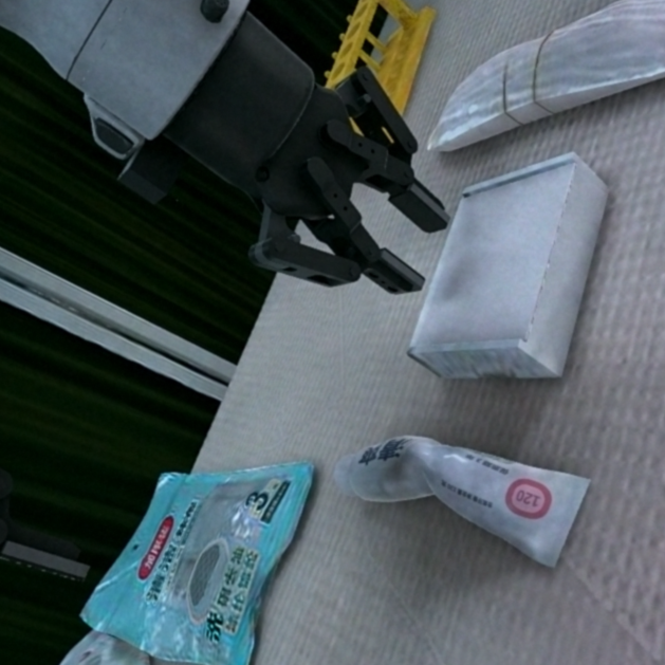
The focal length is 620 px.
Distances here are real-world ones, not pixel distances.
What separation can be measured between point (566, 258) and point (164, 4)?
24.7cm

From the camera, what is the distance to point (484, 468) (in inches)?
12.96

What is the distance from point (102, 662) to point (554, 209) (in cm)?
53.5

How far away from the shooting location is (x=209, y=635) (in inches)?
18.72

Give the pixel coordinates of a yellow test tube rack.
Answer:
(391,66)

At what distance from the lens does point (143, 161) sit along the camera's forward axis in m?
0.35

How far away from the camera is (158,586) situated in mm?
571

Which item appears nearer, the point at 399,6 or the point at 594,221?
the point at 594,221

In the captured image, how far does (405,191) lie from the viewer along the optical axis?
38.1 centimetres

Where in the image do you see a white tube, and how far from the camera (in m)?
[492, 497], 0.321 m

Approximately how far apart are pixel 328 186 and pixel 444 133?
0.24 metres

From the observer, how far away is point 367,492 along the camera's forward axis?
39.1cm

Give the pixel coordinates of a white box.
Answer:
[505,296]

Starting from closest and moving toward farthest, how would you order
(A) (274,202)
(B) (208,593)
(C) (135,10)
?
(C) (135,10) → (A) (274,202) → (B) (208,593)

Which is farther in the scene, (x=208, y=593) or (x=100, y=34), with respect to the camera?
(x=208, y=593)

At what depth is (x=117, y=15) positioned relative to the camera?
0.861ft

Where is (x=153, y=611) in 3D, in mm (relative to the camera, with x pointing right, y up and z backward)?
(-160, -251, -558)

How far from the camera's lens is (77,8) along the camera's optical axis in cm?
26.0

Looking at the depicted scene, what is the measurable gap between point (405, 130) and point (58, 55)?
19.4 cm

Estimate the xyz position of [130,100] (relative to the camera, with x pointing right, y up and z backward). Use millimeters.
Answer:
(-94, 107, -288)
